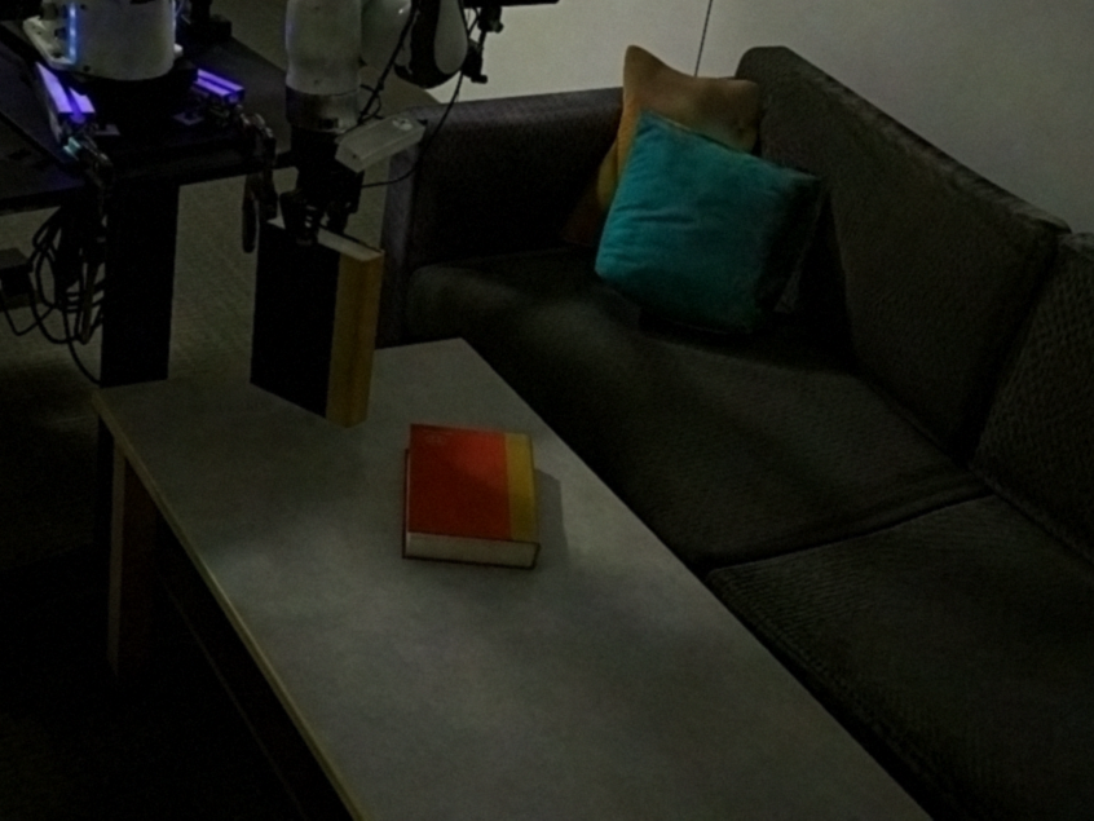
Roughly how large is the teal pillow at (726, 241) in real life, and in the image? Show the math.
True size ~ 30.6 cm
Edges: (614, 197), (793, 268)
Size in the image = sqrt((793 - 614)**2 + (268 - 197)**2) = 193 px
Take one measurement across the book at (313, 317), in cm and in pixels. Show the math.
True size ~ 24.6 cm
Edges: (304, 408), (323, 225)
Size in the image = sqrt((323 - 304)**2 + (408 - 225)**2) = 184 px
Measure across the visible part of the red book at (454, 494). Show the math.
True size ~ 17.4 cm
Edges: (403, 490), (537, 503)
Size in the image = sqrt((537 - 403)**2 + (503 - 490)**2) = 135 px
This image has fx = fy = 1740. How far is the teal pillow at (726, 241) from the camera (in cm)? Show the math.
Distance from the camera = focal length * true size / size in the image = 1740 * 30.6 / 193 = 275.9 cm
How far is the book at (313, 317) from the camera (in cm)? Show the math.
Distance from the camera = focal length * true size / size in the image = 1740 * 24.6 / 184 = 232.6 cm
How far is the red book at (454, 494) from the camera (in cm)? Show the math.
Distance from the camera = focal length * true size / size in the image = 1740 * 17.4 / 135 = 224.3 cm
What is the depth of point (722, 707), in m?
1.92
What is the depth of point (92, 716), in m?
2.39
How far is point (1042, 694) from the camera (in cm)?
211.1
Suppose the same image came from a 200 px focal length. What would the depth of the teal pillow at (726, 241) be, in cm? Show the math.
Distance from the camera = focal length * true size / size in the image = 200 * 30.6 / 193 = 31.7 cm
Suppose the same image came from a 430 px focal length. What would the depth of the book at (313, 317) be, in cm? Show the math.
Distance from the camera = focal length * true size / size in the image = 430 * 24.6 / 184 = 57.5 cm
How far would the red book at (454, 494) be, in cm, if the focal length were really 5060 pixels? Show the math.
Distance from the camera = focal length * true size / size in the image = 5060 * 17.4 / 135 = 652.2 cm
